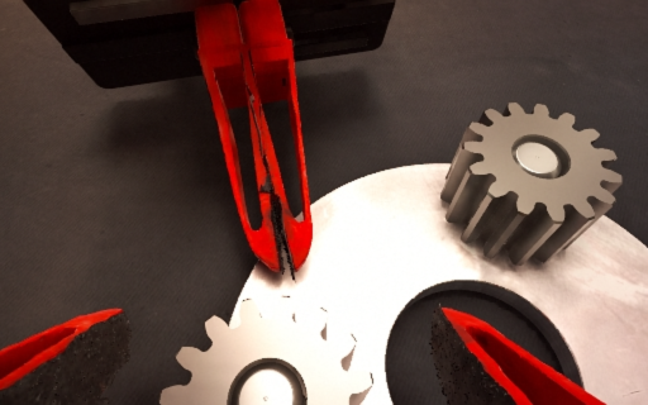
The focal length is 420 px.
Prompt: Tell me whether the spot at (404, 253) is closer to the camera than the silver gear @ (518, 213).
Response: No.

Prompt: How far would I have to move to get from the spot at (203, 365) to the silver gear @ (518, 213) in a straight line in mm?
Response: About 82 mm.

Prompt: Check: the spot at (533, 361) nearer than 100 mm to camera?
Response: Yes.

